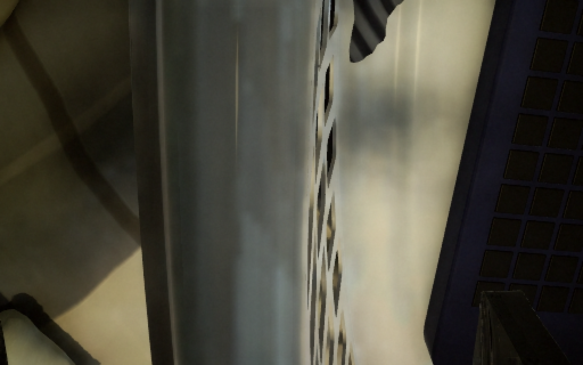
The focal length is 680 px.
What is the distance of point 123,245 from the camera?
0.356 metres

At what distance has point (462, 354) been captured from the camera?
1.288 ft

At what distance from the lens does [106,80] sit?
1.132 feet

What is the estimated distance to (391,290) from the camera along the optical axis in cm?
40.5

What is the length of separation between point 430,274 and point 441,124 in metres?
0.090

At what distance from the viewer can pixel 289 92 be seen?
0.311 feet

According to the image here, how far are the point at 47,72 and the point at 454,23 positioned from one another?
0.211 m

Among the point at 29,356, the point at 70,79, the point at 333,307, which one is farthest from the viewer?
the point at 70,79

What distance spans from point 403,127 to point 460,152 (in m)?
0.035

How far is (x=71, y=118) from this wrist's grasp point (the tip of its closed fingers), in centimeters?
24.0

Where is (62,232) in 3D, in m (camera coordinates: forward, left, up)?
(0.344, 0.115, -0.025)

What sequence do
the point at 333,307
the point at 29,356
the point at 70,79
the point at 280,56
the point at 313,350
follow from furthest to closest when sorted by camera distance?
the point at 70,79 > the point at 29,356 > the point at 333,307 > the point at 313,350 > the point at 280,56

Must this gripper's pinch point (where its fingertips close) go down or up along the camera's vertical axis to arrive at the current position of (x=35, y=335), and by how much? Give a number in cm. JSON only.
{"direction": "down", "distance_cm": 5.3}

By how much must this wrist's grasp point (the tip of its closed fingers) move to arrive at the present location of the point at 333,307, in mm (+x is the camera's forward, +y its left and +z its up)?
(175, -29, -34)

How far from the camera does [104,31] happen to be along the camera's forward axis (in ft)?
1.155

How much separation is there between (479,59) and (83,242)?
0.225 m

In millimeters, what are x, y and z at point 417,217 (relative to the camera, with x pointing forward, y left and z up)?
(386, -71, -20)

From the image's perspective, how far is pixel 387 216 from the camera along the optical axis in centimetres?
38.9

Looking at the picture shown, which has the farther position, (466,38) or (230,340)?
(466,38)

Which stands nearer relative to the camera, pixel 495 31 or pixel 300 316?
pixel 300 316

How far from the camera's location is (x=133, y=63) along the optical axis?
114 millimetres

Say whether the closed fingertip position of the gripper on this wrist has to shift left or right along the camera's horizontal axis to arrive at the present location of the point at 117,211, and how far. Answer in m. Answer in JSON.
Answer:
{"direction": "left", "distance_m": 0.078}

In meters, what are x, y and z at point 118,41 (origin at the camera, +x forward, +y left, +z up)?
(0.349, 0.088, 0.072)

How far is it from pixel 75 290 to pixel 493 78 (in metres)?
0.238

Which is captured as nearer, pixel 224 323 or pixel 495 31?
pixel 224 323

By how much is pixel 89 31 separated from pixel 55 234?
10.5cm

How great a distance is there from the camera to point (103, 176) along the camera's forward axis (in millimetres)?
338
